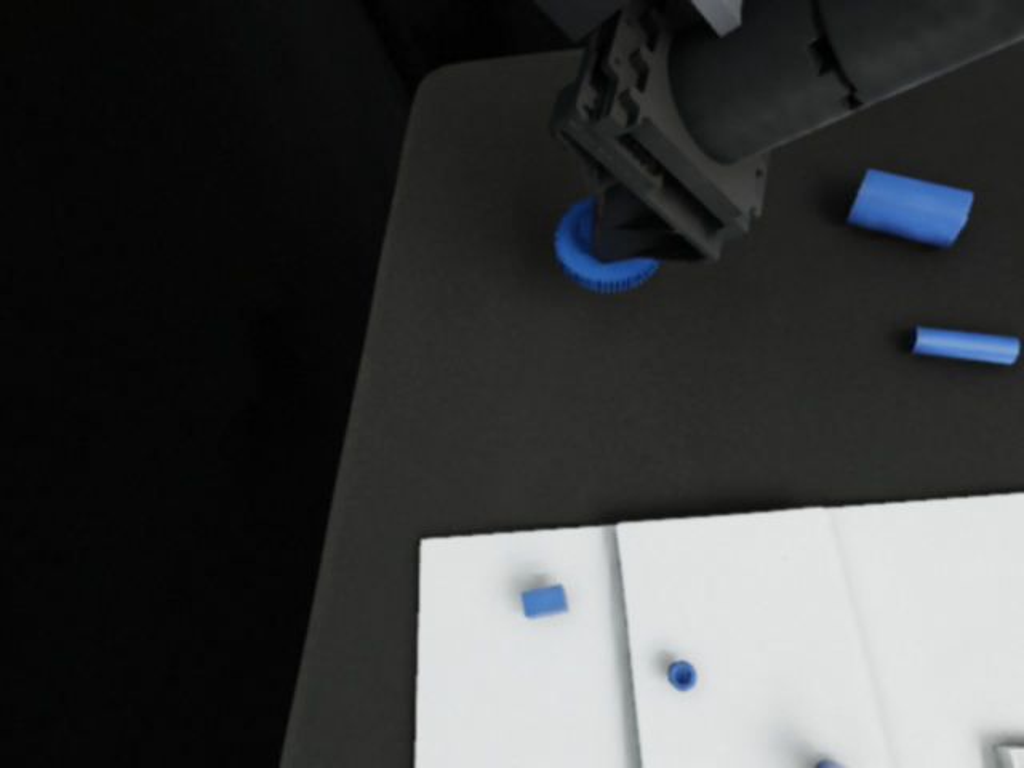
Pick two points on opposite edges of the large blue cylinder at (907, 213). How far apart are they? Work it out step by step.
True span ≈ 3.3 cm
Edge pixels: (902, 236), (917, 179)
Apparent span = sqrt((917 - 902)^2 + (236 - 179)^2) = 59 px
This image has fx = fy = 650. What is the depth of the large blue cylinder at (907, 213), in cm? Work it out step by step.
Distance from the camera = focal length * true span / apparent span = 650 * 3.3 / 59 = 36.4 cm
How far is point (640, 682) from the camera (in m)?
0.313
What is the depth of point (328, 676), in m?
0.359
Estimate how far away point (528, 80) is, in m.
0.517
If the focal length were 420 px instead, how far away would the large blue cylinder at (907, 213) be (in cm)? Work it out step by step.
Distance from the camera = focal length * true span / apparent span = 420 * 3.3 / 59 = 23.5 cm
